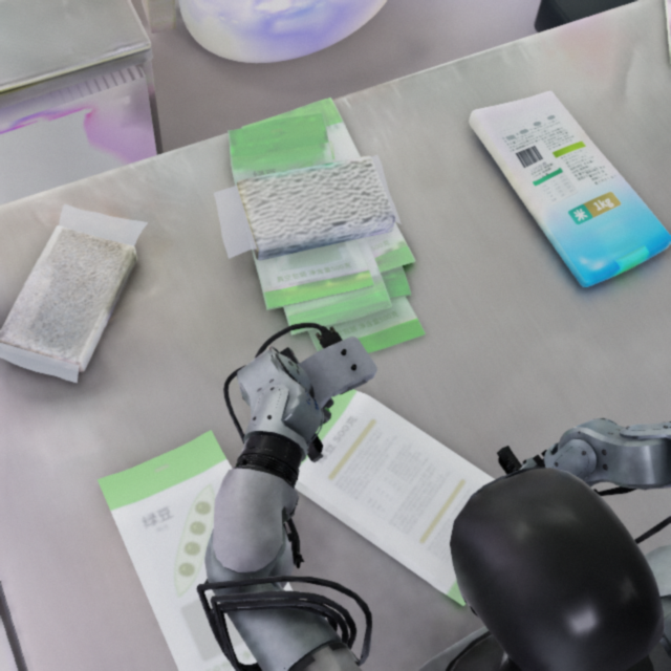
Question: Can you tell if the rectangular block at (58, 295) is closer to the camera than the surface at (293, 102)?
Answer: yes

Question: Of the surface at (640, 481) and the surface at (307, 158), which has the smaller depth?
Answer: the surface at (640, 481)

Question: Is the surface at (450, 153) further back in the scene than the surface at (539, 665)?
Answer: yes

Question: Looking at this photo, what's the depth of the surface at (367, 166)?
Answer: 1.30 m

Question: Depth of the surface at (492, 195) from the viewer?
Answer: 1.36 m

